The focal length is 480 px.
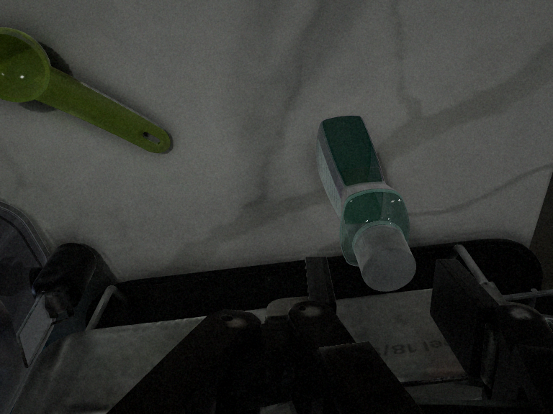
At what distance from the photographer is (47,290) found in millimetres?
298

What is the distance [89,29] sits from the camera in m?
0.27

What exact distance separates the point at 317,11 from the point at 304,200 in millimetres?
122

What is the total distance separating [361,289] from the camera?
366 mm

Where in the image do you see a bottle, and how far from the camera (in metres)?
[377,203], 0.219 metres

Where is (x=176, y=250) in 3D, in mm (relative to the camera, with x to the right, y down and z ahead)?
(-73, 32, 348)

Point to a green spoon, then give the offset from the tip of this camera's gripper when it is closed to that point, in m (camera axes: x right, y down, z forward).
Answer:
[22, 81], offset (-0.182, -0.101, 0.110)

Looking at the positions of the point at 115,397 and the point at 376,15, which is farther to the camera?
the point at 376,15

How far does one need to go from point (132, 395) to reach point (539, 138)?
1.024 feet

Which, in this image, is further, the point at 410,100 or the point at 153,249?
the point at 153,249

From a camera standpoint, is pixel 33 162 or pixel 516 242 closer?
pixel 33 162

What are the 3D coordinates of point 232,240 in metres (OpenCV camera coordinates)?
(-0.032, 0.024, 0.345)

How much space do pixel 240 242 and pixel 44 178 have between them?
0.455 feet

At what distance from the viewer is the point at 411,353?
0.821ft

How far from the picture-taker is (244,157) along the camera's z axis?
313 millimetres

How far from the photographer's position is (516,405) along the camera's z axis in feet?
0.30

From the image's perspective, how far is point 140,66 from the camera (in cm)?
28.1

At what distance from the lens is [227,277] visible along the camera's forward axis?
35.5cm

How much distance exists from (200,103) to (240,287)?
142 mm
